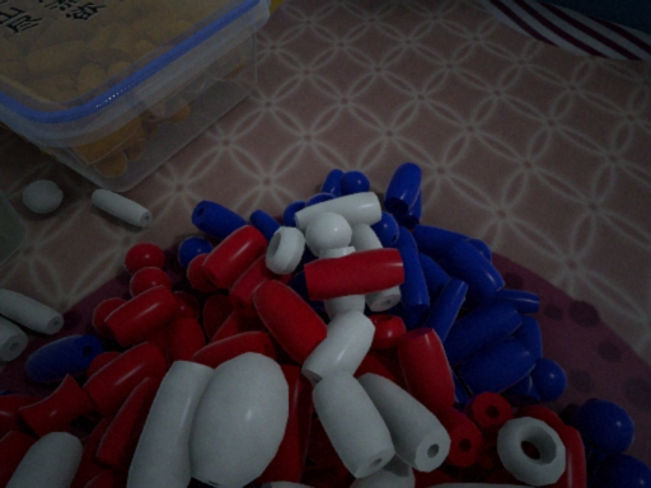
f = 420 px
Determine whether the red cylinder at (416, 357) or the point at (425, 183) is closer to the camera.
the red cylinder at (416, 357)
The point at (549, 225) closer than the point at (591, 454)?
no
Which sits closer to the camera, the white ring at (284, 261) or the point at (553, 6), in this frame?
the white ring at (284, 261)
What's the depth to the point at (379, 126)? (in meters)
about 0.249 m
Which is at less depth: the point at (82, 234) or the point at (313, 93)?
the point at (82, 234)
